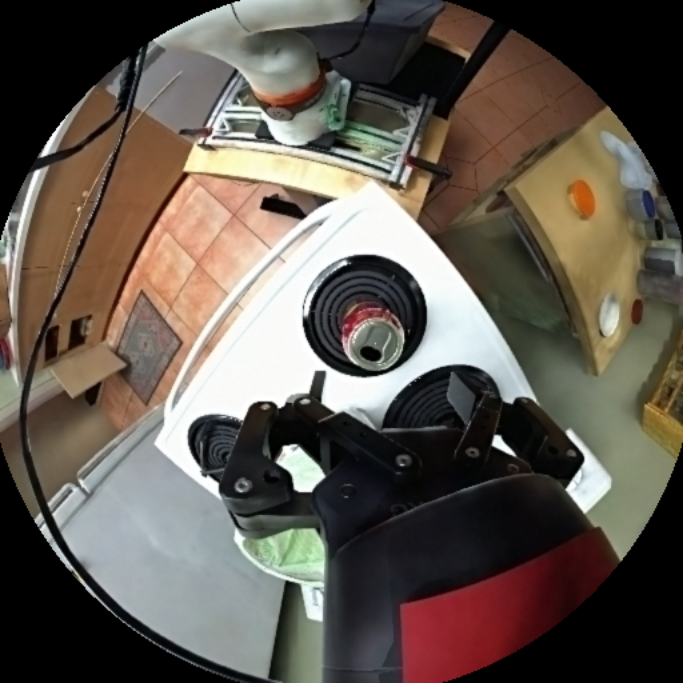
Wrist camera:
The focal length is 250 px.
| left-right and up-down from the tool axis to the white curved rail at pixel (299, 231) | left by 0.108m; up by 0.138m |
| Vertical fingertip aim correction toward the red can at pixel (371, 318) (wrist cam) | up |
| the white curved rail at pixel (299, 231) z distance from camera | 0.390m |
